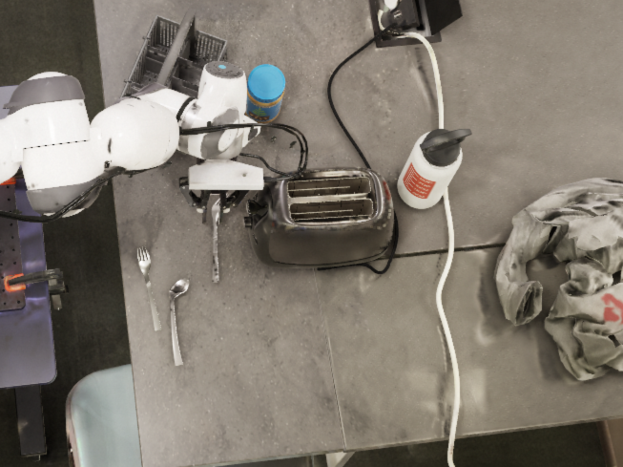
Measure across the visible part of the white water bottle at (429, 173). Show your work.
Actual size ≈ 8.9 cm
Opposite edges: (406, 161), (448, 184)
Apparent size = √((448 − 406)² + (184 − 161)²) = 48 px
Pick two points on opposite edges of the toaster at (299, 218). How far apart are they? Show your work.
Actual size ≈ 28.8 cm
Opposite edges: (242, 223), (393, 212)
Apparent size = √((393 − 242)² + (223 − 212)²) = 151 px
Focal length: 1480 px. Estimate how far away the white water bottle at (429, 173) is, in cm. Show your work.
Depth = focal length × actual size / apparent size = 1480 × 8.9 / 48 = 274.4 cm
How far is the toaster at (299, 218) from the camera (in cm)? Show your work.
Depth = focal length × actual size / apparent size = 1480 × 28.8 / 151 = 282.3 cm
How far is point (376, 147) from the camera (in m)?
2.94
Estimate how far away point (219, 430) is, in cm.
273.7
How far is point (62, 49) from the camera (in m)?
4.00
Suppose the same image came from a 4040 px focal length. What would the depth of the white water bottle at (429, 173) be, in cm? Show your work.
Depth = focal length × actual size / apparent size = 4040 × 8.9 / 48 = 749.1 cm
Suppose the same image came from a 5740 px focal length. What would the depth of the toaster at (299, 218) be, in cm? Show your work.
Depth = focal length × actual size / apparent size = 5740 × 28.8 / 151 = 1094.8 cm
